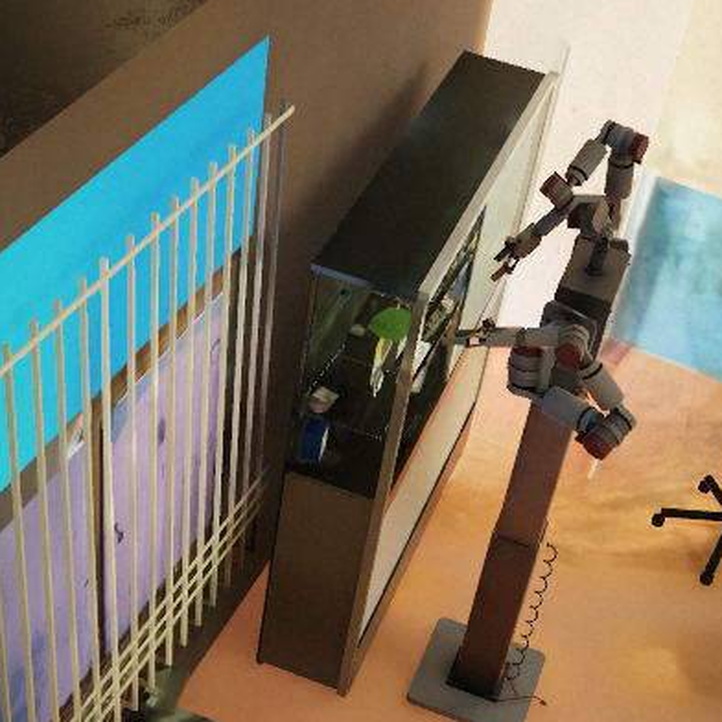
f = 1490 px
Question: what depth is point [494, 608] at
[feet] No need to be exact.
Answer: 17 feet

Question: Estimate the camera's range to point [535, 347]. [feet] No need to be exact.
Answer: 13 feet

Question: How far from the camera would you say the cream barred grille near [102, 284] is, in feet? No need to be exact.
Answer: 11 feet

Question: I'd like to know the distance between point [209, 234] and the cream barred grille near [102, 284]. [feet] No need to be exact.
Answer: 2 feet

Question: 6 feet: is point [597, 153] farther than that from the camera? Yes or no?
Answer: Yes

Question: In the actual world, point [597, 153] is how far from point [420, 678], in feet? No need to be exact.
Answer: 7 feet

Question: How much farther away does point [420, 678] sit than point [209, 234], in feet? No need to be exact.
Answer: 5 feet

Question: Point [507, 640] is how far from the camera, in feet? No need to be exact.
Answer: 17 feet

